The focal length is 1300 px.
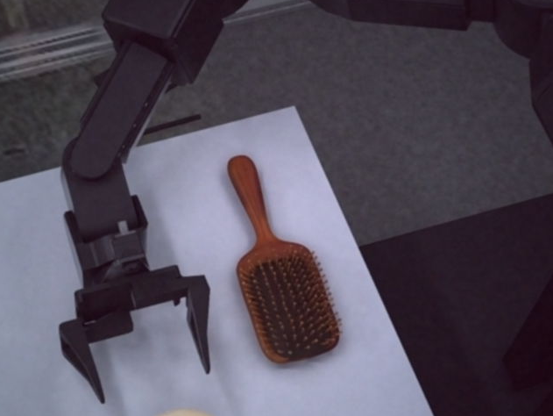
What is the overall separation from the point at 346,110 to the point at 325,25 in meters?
0.194

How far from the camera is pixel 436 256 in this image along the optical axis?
1916 mm

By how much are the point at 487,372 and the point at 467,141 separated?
610 mm

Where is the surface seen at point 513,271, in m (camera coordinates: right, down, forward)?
(0.350, 0.094, 1.915)

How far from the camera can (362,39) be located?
242.1 cm

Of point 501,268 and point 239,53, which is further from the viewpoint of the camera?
point 239,53

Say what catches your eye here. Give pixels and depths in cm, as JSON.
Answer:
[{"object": "brown wooden hairbrush", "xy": [284, 331], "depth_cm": 129.3}]

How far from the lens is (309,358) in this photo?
1.313 m

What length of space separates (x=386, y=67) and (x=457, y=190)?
11.20 inches

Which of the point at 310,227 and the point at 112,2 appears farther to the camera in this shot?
the point at 310,227

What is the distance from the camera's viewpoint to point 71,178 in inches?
49.75

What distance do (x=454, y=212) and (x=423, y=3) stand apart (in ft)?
3.311

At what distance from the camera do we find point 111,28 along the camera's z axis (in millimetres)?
1308

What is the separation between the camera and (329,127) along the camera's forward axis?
2.316m

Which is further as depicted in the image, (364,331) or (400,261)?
(400,261)

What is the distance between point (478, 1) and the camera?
1261 millimetres

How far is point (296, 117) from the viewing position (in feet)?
4.786

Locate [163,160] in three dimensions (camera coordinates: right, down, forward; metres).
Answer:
(-0.123, -0.052, 1.415)
